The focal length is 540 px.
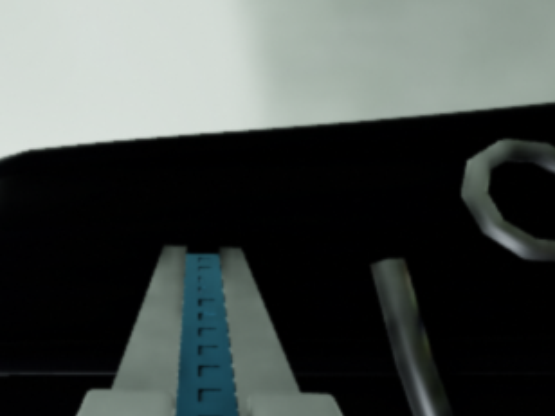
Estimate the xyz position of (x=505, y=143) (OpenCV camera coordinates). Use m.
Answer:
(0.036, -0.010, 0.092)

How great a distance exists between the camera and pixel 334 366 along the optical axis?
0.276 feet

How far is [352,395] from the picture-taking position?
0.083 meters

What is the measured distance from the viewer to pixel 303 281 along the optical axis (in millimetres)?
90

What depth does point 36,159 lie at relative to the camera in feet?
0.353

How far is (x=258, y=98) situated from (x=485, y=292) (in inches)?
7.82

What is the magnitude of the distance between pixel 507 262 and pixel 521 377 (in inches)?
0.71

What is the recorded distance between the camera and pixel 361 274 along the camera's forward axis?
0.091 m

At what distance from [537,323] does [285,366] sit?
0.054 metres

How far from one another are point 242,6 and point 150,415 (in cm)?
21.0

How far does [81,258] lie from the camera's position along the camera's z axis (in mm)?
94

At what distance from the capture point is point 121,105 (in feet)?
0.887

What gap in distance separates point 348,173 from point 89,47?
0.580 feet

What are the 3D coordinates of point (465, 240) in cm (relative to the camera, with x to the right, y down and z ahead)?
(3.0, 0.6, 9.3)

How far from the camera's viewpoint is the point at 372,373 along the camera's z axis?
0.279 ft

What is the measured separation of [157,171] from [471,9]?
0.175 meters

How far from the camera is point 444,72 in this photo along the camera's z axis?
0.262 metres

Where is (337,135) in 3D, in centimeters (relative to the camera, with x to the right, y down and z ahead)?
(1.1, -1.3, 10.5)
